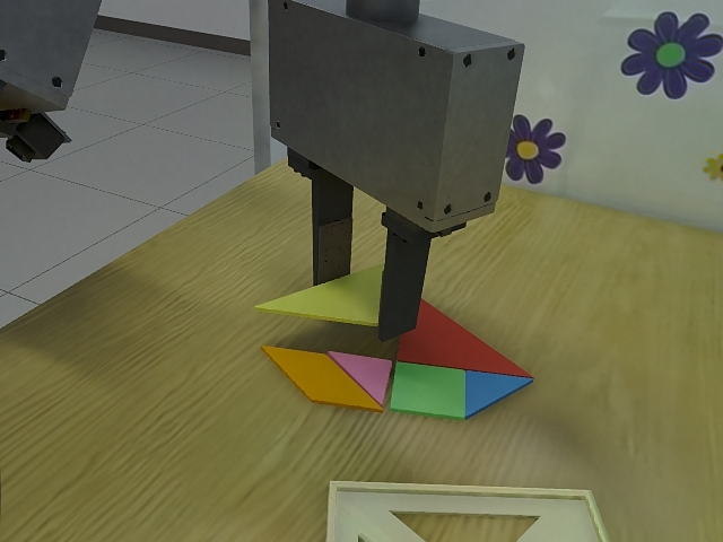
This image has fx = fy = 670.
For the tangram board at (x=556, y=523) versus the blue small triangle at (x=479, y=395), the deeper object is the blue small triangle.
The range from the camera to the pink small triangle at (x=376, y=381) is 39.5 cm.
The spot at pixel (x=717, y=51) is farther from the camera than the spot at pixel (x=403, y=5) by 21.0 cm.
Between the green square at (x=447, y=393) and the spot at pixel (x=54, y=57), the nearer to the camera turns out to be the spot at pixel (x=54, y=57).
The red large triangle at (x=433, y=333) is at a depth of 43.8 cm.
